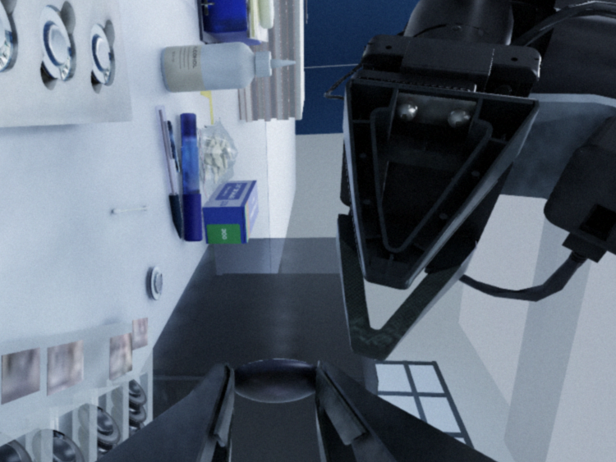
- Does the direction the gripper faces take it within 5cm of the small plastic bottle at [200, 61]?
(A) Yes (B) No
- (B)
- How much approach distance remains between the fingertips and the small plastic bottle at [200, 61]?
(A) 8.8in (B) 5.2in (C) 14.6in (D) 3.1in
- (C)
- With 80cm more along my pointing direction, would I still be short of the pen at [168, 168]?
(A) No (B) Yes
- (A)
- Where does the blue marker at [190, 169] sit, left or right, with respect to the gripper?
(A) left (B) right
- (A)
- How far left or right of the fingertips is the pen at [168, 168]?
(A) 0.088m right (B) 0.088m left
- (B)
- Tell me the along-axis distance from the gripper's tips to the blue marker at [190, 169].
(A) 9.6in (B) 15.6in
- (B)
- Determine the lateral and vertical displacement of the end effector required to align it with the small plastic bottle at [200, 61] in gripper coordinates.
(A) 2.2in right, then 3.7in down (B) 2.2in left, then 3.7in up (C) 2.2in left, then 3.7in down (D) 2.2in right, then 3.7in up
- (B)
